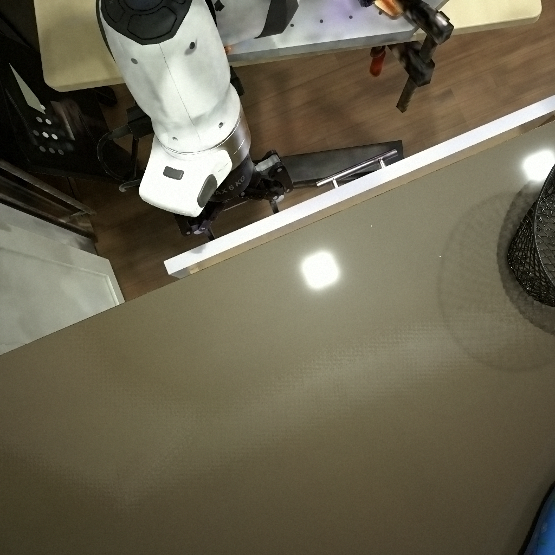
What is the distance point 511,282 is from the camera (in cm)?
59.1

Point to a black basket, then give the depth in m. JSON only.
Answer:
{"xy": [548, 181], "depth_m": 0.489}

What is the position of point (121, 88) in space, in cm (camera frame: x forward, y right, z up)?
(159.9, -50.3, 60.7)

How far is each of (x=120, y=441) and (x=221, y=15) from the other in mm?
470

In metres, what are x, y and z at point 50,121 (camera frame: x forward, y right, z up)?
(1.221, -0.557, 0.383)

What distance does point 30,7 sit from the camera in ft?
4.543

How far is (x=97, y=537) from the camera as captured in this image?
57.8cm

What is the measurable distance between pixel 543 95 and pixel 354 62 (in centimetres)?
60.2

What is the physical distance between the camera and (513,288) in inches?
23.22

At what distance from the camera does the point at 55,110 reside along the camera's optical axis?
123.9cm

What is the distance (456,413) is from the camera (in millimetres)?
579

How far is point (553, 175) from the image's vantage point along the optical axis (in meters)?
0.513

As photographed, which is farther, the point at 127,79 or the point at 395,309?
the point at 395,309

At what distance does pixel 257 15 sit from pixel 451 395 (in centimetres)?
45.3

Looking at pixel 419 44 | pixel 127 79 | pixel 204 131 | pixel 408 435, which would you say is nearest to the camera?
pixel 127 79

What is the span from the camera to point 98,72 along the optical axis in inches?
26.61

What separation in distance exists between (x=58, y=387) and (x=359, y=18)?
0.610m

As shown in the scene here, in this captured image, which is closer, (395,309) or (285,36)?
(395,309)
